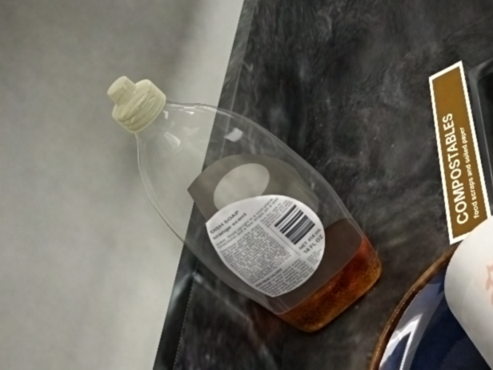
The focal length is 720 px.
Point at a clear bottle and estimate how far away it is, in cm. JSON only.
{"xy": [279, 259], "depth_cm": 46.7}
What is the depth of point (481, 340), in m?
0.343
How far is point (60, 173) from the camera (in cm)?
44.7
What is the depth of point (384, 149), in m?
0.606
